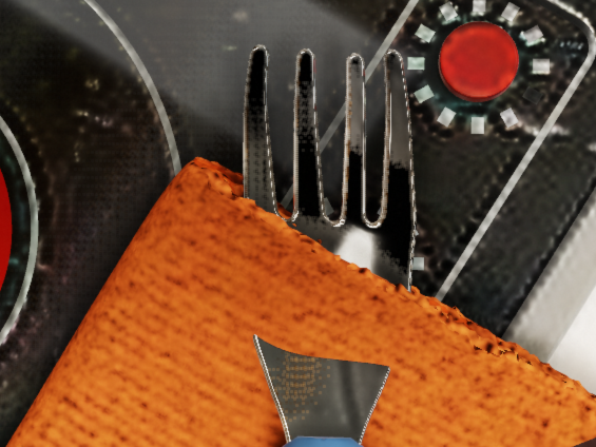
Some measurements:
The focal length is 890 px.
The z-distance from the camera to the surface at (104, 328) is 5 in.
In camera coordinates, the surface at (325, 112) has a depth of 6 in.
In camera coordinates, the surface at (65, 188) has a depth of 6 in.
